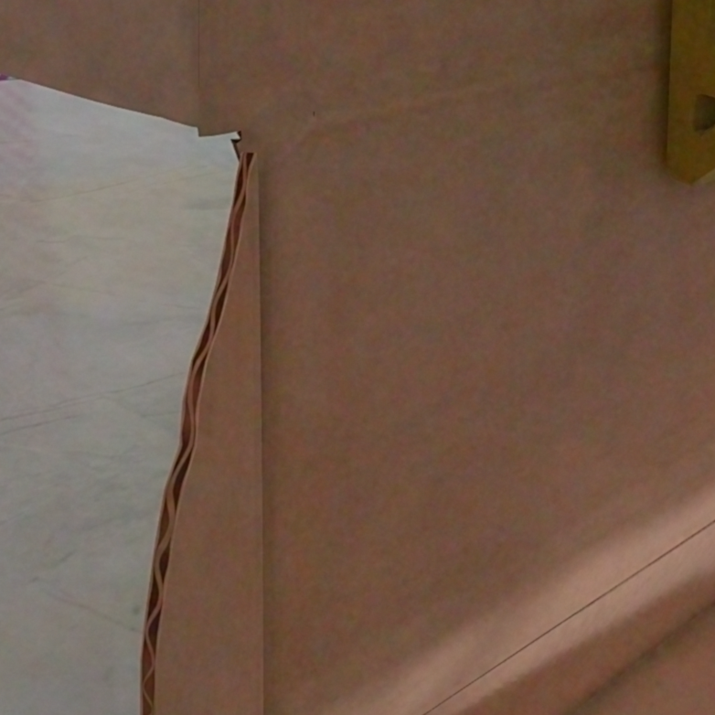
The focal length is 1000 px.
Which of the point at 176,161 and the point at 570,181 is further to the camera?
the point at 176,161

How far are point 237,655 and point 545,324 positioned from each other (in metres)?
0.058

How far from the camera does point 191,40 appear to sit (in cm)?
7.9

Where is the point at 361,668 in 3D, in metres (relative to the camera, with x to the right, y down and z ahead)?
(0.001, 0.044, 0.139)

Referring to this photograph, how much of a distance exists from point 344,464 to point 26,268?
0.282 m

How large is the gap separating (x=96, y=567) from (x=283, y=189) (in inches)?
6.88

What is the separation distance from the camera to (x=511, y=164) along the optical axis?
0.362ft

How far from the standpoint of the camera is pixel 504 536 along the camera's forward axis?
148 mm

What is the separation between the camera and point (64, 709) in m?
0.209

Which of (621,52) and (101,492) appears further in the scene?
(101,492)

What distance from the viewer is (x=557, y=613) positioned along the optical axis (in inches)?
6.85

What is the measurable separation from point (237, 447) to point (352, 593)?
4.7cm

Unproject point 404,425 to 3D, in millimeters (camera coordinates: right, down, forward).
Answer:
(6, 8, 120)

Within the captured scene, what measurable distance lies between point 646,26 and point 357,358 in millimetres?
51

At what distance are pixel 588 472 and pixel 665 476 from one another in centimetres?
2.7

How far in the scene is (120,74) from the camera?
82 millimetres

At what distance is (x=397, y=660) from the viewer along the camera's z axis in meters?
0.145

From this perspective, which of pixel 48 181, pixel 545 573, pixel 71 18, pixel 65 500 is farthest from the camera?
pixel 48 181

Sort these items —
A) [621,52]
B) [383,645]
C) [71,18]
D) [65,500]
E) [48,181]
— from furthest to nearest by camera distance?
[48,181], [65,500], [383,645], [621,52], [71,18]

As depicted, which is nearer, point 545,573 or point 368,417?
point 368,417

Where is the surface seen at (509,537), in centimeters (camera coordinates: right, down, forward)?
(2.3, 2.7, 14.9)

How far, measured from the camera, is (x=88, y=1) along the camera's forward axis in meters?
0.079

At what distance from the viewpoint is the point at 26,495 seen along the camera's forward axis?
26.4 cm
